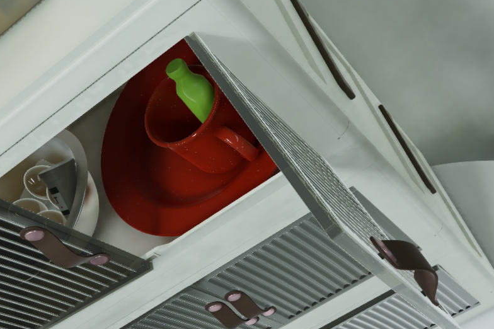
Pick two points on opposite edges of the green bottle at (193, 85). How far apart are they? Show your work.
Real size ≈ 3.0 cm
Endpoints: (180, 98), (204, 76)
Apparent size = √((204 - 180)² + (98 - 76)²) = 33 px
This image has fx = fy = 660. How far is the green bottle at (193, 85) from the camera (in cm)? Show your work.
Distance from the camera = focal length · real size / apparent size = 660 · 3.0 / 33 = 60.0 cm
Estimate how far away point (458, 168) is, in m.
1.112
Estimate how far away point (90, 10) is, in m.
0.428
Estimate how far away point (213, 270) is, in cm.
66.1
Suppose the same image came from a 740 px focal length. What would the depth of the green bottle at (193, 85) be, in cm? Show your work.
Distance from the camera = focal length · real size / apparent size = 740 · 3.0 / 33 = 67.3 cm
